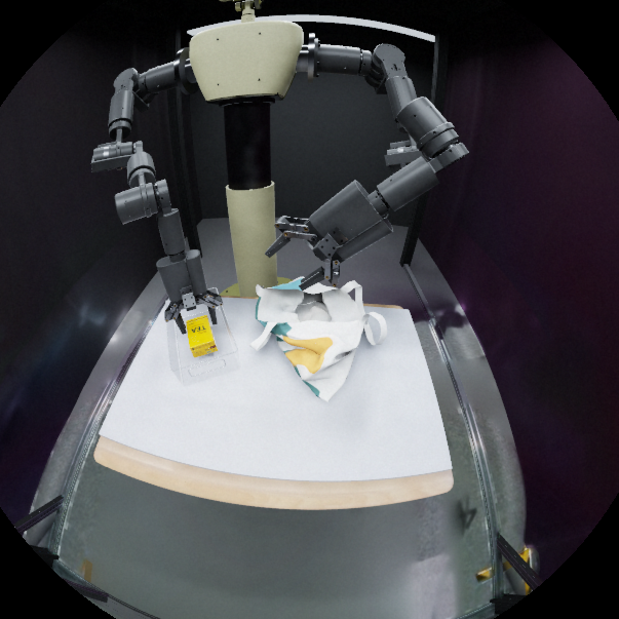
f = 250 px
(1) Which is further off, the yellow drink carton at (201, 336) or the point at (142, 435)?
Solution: yellow drink carton at (201, 336)
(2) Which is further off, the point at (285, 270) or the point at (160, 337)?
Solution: point at (285, 270)
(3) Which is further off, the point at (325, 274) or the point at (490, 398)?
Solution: point at (490, 398)
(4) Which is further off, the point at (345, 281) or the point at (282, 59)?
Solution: point at (345, 281)
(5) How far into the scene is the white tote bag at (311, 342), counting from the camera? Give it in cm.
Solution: 55.5
